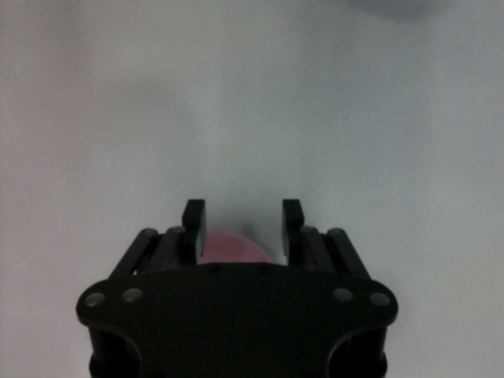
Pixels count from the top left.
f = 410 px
The axial distance from the jaws to pixel 204,53 is 13.8 cm.
The fingertips would draw even with pixel 217,44 after a forward move of 14.2 cm.
Depth aside, aligning with pixel 217,44 needs a move of 2.1 cm to the left and 6.2 cm up.
The fingertips would draw even with pixel 150,127 after a forward move of 11.1 cm.
To line the gripper up with pixel 150,127, it needs to move 6.6 cm to the left.
